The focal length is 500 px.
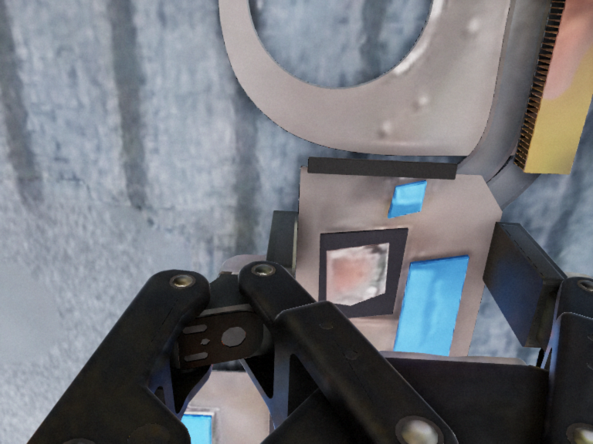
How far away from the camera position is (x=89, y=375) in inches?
3.42

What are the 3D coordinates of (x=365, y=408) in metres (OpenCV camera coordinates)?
(0.011, 0.029, 0.078)

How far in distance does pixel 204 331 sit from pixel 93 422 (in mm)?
40

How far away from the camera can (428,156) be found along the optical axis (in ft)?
0.516

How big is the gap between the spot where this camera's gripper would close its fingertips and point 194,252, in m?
0.067

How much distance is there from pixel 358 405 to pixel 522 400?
0.107 ft

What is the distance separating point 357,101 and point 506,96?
4.3cm

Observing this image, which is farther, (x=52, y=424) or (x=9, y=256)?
(x=9, y=256)

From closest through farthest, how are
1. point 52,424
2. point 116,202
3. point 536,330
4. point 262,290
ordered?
point 52,424 → point 262,290 → point 536,330 → point 116,202

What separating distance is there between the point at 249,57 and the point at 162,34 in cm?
2.6

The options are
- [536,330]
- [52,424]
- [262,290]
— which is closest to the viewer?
[52,424]

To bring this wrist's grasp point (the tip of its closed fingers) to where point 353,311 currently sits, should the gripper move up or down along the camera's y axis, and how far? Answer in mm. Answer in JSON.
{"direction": "down", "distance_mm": 28}

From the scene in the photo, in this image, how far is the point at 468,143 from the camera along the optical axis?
152mm

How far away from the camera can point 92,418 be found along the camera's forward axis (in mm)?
79

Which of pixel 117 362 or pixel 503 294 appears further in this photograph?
pixel 503 294

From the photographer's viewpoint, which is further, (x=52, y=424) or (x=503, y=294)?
(x=503, y=294)

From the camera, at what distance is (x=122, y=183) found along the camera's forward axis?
16.3 cm

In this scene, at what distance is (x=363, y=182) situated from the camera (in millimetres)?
158

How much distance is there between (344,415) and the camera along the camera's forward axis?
0.264ft

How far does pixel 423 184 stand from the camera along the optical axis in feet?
0.508

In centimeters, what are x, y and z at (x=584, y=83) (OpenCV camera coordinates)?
(7.8, -3.7, 13.5)

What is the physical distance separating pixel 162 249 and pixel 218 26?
76 mm

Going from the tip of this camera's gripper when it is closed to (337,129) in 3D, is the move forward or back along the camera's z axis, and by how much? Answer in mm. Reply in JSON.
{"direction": "back", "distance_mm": 22}

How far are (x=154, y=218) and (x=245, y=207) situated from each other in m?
0.031

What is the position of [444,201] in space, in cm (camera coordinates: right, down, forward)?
(4.7, -0.7, 16.0)

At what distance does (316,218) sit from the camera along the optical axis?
6.43 inches

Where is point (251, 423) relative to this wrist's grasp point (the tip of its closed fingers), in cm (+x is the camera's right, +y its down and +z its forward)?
(-5.0, 7.7, 2.9)
